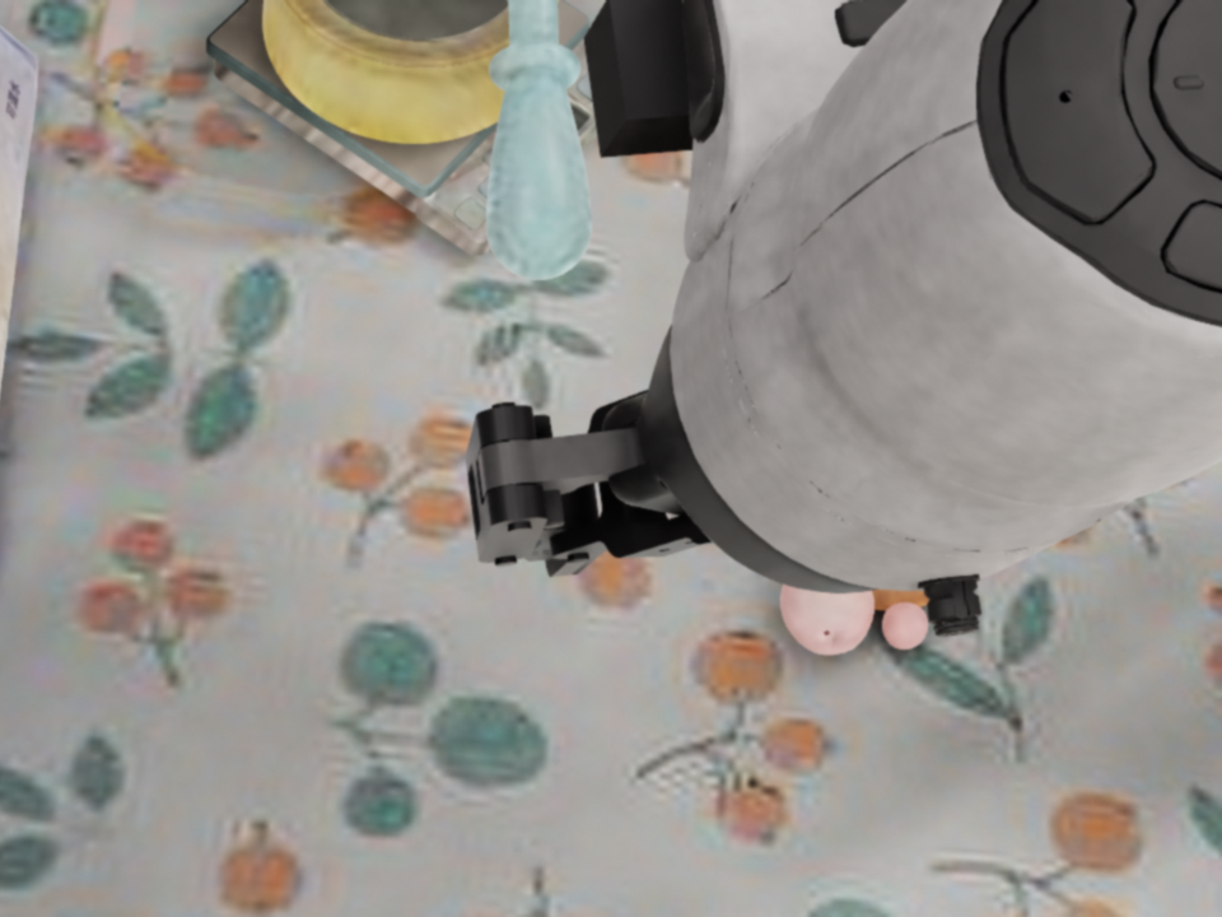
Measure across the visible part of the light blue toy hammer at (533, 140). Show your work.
Actual span ≈ 2.5 cm
Edges: (493, 140), (579, 140)
Span in pixels = 579 - 493 = 86 px
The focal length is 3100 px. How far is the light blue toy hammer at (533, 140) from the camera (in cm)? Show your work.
Depth = focal length * actual span / span in pixels = 3100 * 2.5 / 86 = 90.1 cm
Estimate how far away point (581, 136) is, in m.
1.07
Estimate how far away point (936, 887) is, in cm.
94.9
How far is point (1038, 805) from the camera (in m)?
0.97
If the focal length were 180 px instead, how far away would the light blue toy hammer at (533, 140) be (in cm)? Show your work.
Depth = focal length * actual span / span in pixels = 180 * 2.5 / 86 = 5.2 cm
